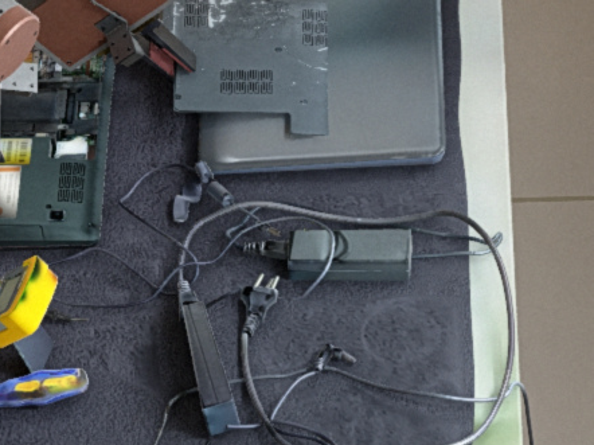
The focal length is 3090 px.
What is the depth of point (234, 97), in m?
3.026
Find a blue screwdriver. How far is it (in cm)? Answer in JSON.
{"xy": [12, 397], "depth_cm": 280.3}
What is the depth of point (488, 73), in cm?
305.6
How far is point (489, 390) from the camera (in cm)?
277.3
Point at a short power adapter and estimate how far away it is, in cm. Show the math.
Pixel: (376, 246)
Edge pixels: (333, 254), (410, 254)
Apparent size = 410 - 333 = 77 px
Real size ~ 7.2 cm
Distance from the camera = focal length * real size / apparent size = 3090 * 7.2 / 77 = 288.9 cm
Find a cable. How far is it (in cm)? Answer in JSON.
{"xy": [327, 352], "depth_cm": 280.2}
